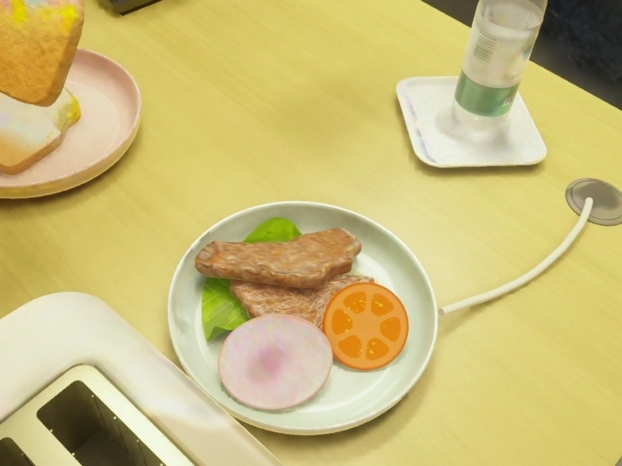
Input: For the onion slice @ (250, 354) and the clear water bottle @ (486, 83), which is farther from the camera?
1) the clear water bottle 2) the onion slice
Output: 1
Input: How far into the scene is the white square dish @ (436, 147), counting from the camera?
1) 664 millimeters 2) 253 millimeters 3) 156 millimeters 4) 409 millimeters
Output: 1
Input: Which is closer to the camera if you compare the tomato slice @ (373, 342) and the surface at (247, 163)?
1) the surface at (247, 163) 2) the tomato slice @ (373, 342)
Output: 2
